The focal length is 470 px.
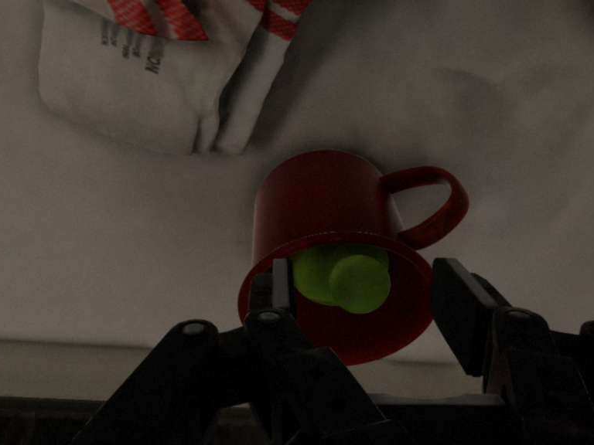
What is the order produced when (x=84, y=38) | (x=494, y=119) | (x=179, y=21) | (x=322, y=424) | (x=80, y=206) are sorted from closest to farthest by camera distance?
1. (x=322, y=424)
2. (x=179, y=21)
3. (x=84, y=38)
4. (x=494, y=119)
5. (x=80, y=206)

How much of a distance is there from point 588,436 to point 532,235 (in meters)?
0.26

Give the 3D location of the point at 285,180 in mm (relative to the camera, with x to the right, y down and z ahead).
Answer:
(-6, -22, 243)

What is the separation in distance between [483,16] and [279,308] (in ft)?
0.57

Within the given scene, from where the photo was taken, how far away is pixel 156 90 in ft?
0.66

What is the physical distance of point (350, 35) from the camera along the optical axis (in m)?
0.22

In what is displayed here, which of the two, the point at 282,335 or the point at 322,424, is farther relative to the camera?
the point at 282,335

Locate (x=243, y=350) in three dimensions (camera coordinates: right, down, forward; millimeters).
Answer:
(-13, 31, 114)

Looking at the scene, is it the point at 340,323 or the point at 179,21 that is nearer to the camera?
the point at 179,21

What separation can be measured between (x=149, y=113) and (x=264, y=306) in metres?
0.12

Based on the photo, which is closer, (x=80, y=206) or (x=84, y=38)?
(x=84, y=38)

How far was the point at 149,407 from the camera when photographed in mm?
87

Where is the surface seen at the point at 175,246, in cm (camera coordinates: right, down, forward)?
(-7.8, 1.6, 30.1)

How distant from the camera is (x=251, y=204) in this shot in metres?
0.28

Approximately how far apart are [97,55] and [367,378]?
299 mm

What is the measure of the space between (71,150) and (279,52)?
0.14 m

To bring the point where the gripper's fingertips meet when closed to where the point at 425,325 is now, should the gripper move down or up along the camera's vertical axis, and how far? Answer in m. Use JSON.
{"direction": "down", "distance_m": 0.027}

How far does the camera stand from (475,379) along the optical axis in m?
0.39

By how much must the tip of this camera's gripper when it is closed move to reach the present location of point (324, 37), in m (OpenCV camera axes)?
(-0.009, -0.108, 0.054)

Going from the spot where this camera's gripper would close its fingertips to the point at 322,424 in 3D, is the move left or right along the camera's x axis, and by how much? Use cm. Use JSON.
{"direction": "left", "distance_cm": 1.7}

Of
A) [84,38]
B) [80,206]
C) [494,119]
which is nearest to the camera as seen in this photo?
[84,38]

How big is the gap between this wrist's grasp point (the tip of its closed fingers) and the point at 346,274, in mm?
6

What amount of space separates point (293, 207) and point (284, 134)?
5.2 centimetres

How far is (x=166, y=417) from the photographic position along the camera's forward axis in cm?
8.7

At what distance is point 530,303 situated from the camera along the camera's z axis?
35.4 centimetres

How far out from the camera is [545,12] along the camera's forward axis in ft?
0.73

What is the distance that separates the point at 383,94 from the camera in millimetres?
243
